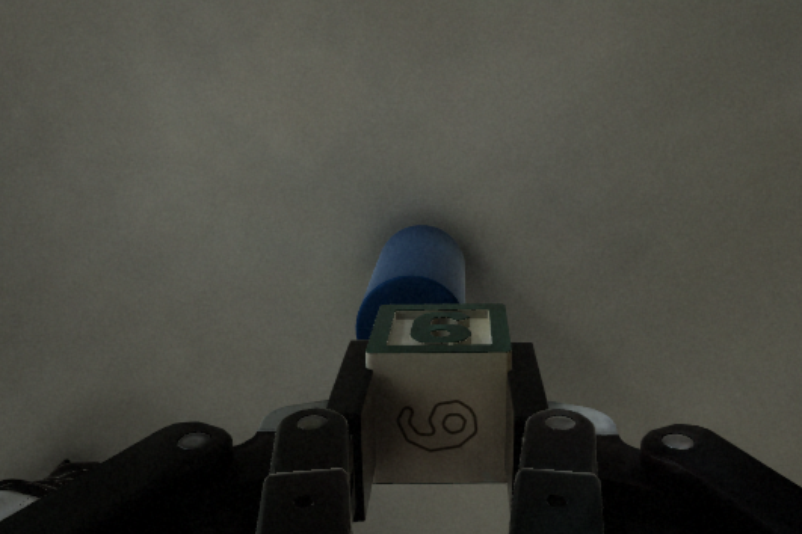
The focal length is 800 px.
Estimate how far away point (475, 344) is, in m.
0.164
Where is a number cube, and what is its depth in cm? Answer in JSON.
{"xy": [438, 347], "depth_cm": 16.3}
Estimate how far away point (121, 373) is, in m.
0.277
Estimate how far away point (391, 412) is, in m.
0.165
